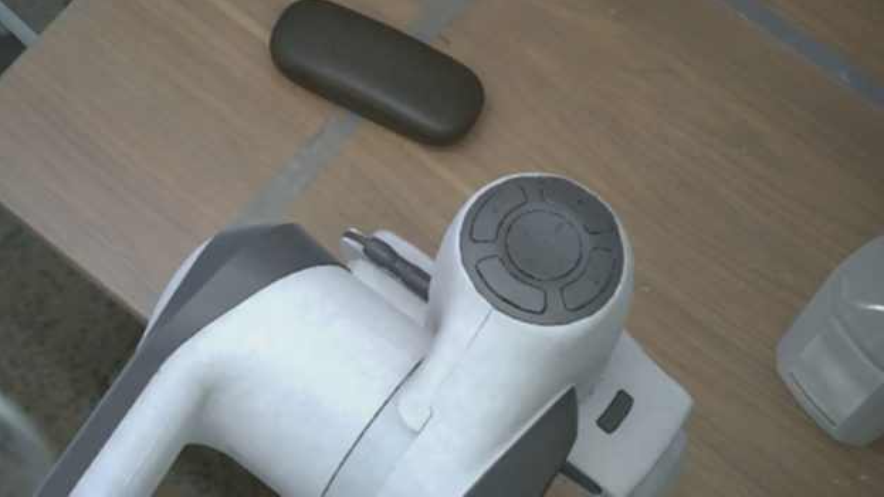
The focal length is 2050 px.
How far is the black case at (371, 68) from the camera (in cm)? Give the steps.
Real size ≈ 16.4 cm
Opposite edges: (275, 22), (477, 120)
Size in pixels = √((477 - 275)² + (120 - 22)²) = 225 px
Depth = focal length × real size / size in pixels = 2050 × 16.4 / 225 = 149.4 cm
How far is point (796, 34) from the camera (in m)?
1.517
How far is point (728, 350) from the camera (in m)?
1.437
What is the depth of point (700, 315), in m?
1.445
